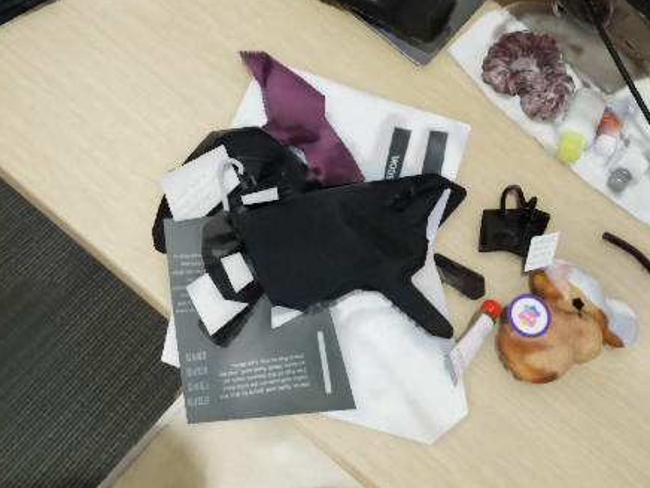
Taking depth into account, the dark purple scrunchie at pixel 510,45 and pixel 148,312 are 847 mm apart.
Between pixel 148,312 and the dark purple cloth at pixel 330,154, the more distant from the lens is pixel 148,312.
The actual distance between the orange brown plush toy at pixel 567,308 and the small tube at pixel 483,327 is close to 81 mm.
